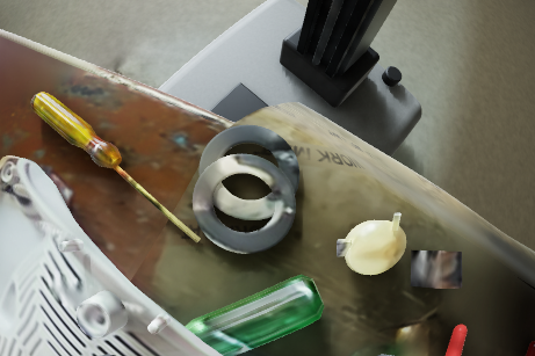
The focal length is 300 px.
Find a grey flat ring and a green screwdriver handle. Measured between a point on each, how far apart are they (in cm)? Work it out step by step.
Grey flat ring: at (280, 197), depth ≈ 19.0 cm
Green screwdriver handle: at (237, 333), depth ≈ 15.7 cm
Offset across the image ≈ 8.1 cm
Depth offset = 19.0 - 15.7 = 3.3 cm
Distance = sqrt(offset across the image^2 + depth offset^2) = sqrt(8.1^2 + 3.3^2) = 8.7 cm
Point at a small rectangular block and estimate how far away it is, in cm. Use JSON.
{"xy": [426, 275], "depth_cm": 16.9}
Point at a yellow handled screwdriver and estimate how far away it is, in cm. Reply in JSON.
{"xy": [63, 118], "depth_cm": 19.3}
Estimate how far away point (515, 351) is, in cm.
17.9
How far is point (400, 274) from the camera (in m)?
0.191
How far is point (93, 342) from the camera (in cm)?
13.5
